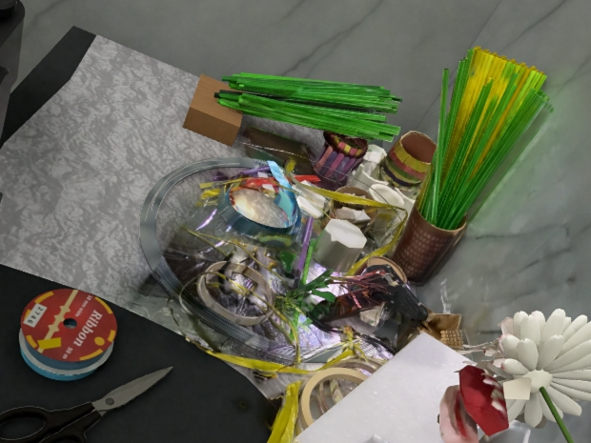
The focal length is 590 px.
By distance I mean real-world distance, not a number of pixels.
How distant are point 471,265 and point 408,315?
0.122 metres

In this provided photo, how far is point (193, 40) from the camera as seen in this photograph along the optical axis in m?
0.978

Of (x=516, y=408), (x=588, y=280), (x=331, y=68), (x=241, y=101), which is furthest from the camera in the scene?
(x=331, y=68)

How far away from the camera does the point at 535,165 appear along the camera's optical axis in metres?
0.691

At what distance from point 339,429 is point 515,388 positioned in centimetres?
16.0

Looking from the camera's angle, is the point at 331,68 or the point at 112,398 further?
the point at 331,68

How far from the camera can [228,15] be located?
956 mm

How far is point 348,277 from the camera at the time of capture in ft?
2.184

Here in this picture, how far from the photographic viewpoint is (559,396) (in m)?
0.387

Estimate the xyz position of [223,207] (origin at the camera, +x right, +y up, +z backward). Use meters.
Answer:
(-0.091, 0.017, -0.735)

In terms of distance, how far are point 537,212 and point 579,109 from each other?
0.116 m

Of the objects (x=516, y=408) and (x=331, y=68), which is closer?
(x=516, y=408)

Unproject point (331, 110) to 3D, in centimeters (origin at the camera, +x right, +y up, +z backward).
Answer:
(4.8, 15.4, -84.9)

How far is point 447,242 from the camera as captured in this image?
76.8cm

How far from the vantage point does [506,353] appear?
37.4 cm

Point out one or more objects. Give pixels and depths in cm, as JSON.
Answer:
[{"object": "tape ring", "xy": [248, 271], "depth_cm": 66.8}, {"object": "white artificial flower", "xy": [546, 386], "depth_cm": 37.9}, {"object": "ribbon spool", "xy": [63, 348], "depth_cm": 45.1}]

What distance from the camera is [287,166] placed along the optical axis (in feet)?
2.938

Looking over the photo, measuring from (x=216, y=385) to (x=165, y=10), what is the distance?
0.655 metres
